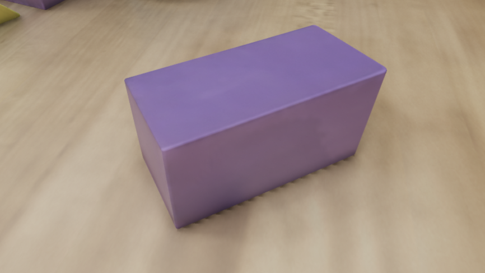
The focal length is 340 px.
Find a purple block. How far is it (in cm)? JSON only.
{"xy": [251, 108], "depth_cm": 9.6}
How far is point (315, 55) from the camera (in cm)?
11.5
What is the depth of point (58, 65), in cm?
19.4
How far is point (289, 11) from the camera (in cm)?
22.5
